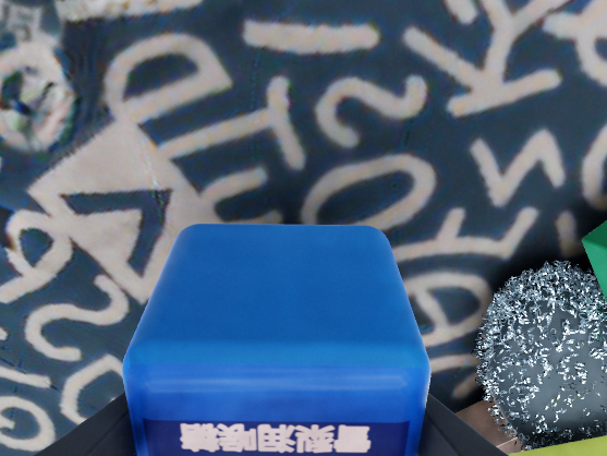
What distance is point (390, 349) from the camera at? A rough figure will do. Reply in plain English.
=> Around 0.09 meters.
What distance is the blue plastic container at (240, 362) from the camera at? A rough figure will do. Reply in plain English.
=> Around 0.08 meters.
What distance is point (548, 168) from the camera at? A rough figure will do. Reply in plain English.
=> Around 0.16 meters.
